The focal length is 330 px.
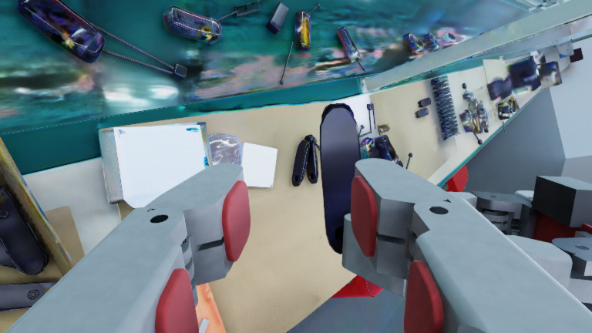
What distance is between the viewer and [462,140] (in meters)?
1.50

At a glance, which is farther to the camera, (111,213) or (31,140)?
(111,213)

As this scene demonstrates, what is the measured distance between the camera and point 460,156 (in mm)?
1449

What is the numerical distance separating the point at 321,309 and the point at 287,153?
1344 millimetres

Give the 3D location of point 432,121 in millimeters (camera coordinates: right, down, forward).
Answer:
(518, -172, 1275)

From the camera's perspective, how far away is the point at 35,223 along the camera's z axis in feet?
1.21

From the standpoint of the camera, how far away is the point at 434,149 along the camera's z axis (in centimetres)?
125.0

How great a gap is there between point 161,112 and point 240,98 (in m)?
0.16

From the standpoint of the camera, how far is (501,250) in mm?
90

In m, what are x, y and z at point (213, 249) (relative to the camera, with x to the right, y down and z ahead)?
(-0.032, 0.033, 0.132)

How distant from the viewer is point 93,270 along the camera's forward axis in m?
0.09

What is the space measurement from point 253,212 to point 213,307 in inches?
6.88

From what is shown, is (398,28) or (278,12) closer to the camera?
(278,12)

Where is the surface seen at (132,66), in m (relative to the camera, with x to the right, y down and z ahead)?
(-0.248, -0.152, 0.510)

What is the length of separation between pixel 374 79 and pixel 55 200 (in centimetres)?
79.5

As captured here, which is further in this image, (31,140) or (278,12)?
(278,12)

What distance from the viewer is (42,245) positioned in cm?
38.7

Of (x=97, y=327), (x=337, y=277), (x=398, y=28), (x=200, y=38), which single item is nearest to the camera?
(x=97, y=327)

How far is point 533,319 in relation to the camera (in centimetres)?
6.9

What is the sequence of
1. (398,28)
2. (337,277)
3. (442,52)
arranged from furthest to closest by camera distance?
(398,28) > (442,52) > (337,277)

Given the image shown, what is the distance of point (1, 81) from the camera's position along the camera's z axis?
397 millimetres

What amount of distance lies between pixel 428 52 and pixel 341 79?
0.71 m
